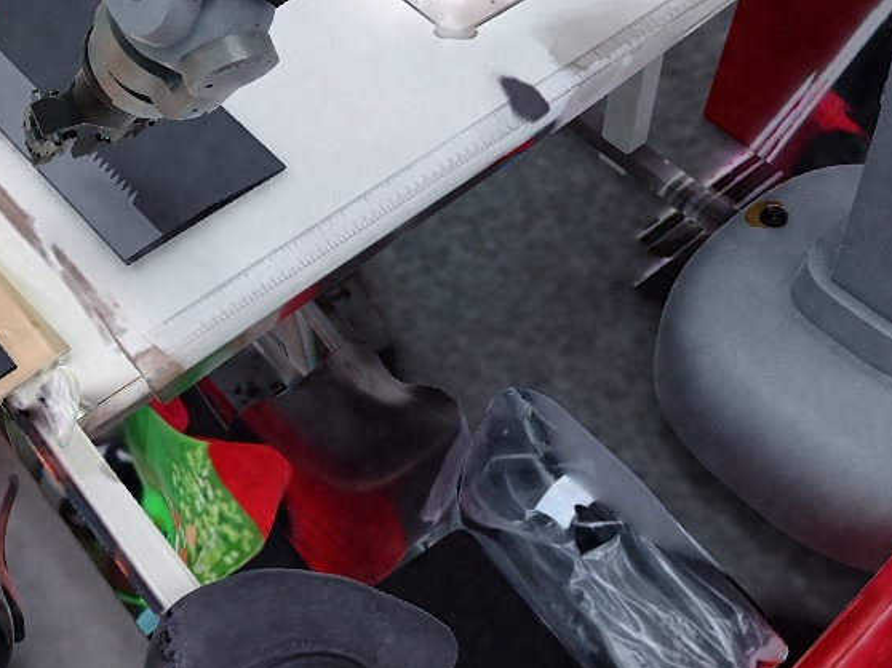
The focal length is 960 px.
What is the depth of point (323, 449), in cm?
119.6
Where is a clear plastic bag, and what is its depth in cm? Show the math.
Position in the image: (555, 508)
Endpoints: (548, 617), (667, 511)
Apparent span = √((667 - 548)² + (617 - 511)²) = 159 px
Real span ≈ 15.9 cm
Depth = focal length × real span / apparent span = 960 × 15.9 / 159 = 96.0 cm
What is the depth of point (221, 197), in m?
0.817
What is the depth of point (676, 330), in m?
1.344
